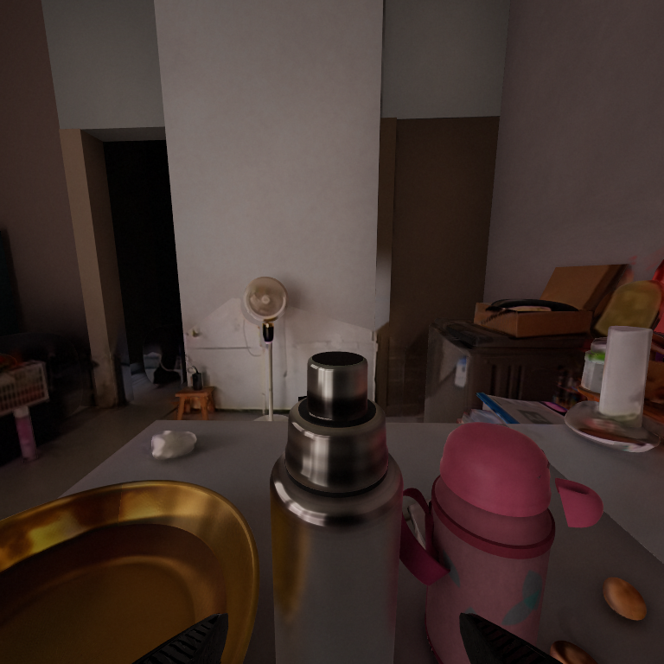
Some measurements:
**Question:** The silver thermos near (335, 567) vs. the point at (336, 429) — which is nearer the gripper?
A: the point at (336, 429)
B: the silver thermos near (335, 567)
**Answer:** B

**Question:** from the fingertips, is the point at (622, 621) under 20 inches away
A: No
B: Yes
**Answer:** B

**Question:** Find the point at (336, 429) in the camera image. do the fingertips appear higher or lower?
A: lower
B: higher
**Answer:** A

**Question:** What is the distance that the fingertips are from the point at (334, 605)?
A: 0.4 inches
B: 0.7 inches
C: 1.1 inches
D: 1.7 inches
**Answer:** D

